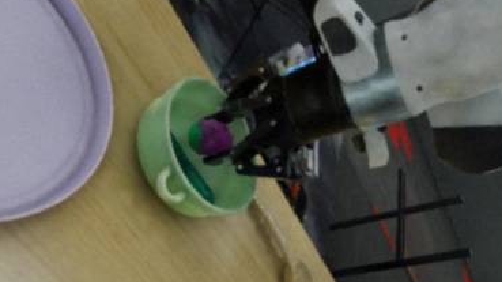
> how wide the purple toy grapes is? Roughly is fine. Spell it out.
Five centimetres.
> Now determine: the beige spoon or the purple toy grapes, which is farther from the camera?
The beige spoon.
